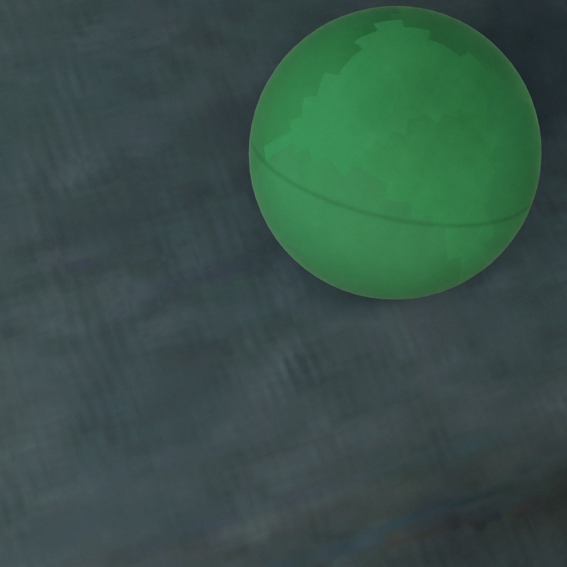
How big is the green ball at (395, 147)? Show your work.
Actual span ≈ 6.1 cm
Endpoints: (395, 6), (395, 299)
Span in pixels = 299 − 6 = 293 px
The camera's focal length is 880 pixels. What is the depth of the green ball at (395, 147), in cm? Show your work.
Depth = focal length × actual span / span in pixels = 880 × 6.1 / 293 = 18.3 cm
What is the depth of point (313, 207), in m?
0.177
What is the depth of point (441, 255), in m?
0.179
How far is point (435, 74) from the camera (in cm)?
17.2
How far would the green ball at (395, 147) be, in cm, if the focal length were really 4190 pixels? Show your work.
Depth = focal length × actual span / span in pixels = 4190 × 6.1 / 293 = 87.2 cm
